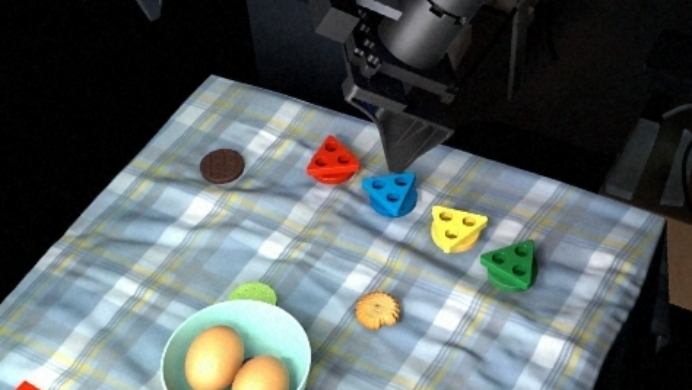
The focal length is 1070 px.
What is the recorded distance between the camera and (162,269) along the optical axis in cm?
98.2

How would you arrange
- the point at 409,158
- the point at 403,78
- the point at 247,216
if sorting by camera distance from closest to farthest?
the point at 403,78
the point at 409,158
the point at 247,216

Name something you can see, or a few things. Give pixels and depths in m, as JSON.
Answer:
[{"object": "red triangle", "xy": [340, 157], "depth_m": 1.046}, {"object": "brown egg", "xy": [216, 364], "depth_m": 0.842}, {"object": "dark brown cookie", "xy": [229, 165], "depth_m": 1.059}, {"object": "green triangle", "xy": [505, 268], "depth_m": 0.937}]

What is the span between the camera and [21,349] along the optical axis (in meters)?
0.926

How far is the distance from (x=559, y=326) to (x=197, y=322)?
30.4 cm

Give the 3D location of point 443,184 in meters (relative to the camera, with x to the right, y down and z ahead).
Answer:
(0.094, -0.010, 1.035)

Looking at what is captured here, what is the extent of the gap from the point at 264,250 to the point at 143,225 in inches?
4.77

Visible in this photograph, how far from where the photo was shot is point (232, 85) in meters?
1.148

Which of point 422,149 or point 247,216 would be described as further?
point 247,216

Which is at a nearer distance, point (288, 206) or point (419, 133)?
point (419, 133)

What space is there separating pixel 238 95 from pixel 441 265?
312 mm

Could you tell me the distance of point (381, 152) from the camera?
1069mm

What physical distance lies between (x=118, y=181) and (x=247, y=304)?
253 millimetres

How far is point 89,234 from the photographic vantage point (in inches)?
39.94

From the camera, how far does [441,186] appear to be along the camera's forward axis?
103.4cm

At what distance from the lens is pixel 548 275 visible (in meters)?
0.947

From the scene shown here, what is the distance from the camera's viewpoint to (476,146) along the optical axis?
73.01 inches

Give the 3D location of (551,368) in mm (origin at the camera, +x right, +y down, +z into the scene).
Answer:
(169, 143, 880)
